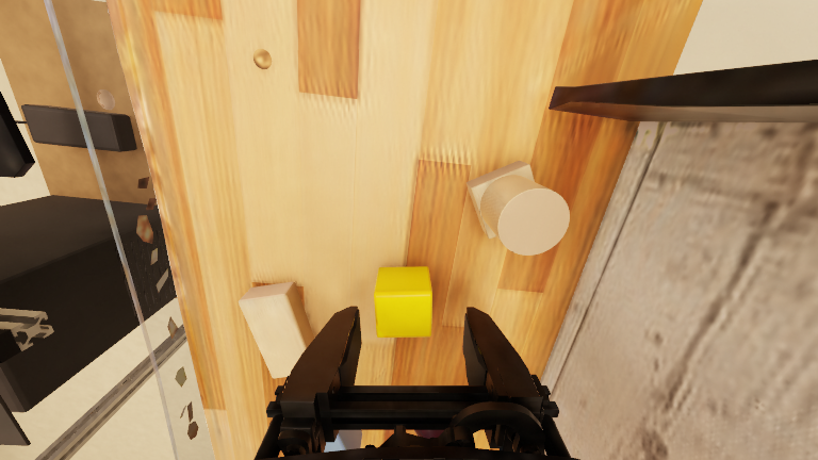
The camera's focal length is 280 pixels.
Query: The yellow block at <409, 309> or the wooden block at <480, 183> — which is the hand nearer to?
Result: the yellow block
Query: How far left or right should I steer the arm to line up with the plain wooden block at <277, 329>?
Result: left: 80 mm
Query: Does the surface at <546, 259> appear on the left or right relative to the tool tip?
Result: right
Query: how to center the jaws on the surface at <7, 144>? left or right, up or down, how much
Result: left: 219 mm; up: 82 mm
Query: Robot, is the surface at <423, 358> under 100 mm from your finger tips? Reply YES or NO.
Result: YES
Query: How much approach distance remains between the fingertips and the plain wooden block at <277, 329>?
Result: 21 mm
